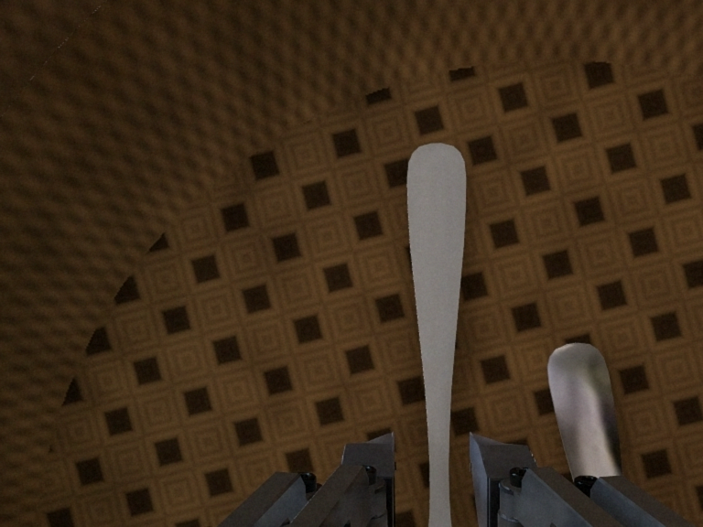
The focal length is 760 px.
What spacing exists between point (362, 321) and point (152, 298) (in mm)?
69

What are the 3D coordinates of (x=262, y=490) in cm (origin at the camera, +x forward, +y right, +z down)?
(14.0, -1.6, 4.2)

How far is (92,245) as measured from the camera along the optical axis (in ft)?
0.781

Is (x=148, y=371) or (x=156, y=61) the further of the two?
(x=148, y=371)

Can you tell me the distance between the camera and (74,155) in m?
0.221

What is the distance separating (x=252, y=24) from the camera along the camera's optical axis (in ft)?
0.729

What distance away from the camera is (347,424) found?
244 mm

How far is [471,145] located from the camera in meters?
0.241

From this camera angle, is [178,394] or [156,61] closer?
[156,61]

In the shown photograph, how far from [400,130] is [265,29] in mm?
52

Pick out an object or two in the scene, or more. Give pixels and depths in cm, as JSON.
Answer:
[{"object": "loose silver spoon", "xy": [443, 274], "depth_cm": 23.6}]

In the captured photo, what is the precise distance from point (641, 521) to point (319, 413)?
0.425ft

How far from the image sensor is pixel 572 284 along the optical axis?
239 mm

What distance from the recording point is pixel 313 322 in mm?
245

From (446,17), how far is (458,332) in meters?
0.097

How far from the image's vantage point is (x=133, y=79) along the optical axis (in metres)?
0.218

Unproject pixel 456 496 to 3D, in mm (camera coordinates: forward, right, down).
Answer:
(242, 33, 74)

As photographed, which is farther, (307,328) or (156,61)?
(307,328)
